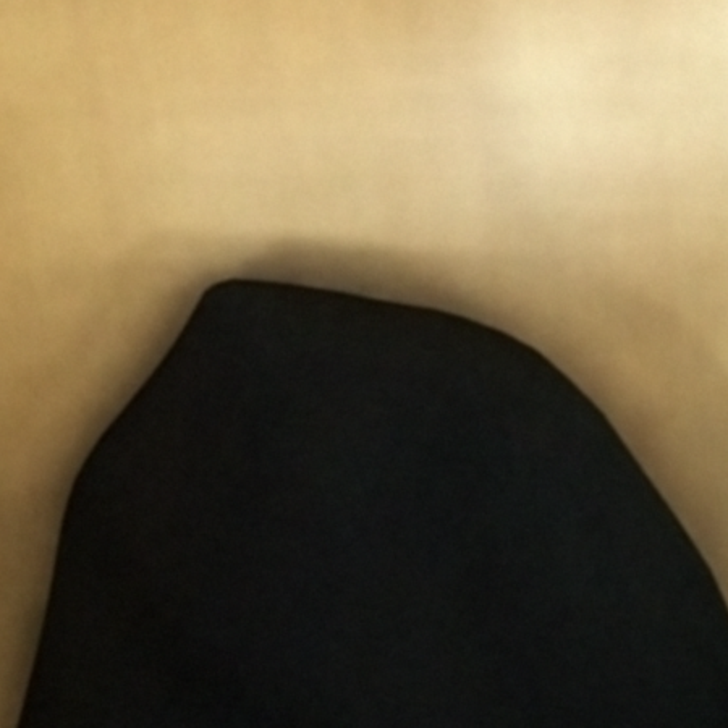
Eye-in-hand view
What depth would a depth sensor at the camera report for the point at 696,474? A rough figure will do.
Close to 14 cm.
Depth to the point at 36,393, please. A rough figure will do.
About 14 cm from the camera.
Which is the closer of the two, the point at 8,552 or the point at 607,461?
The point at 607,461, I think.
how far away is the point at 8,424 from the camera in this shot
A rough figure will do.
Estimated at 14 cm.
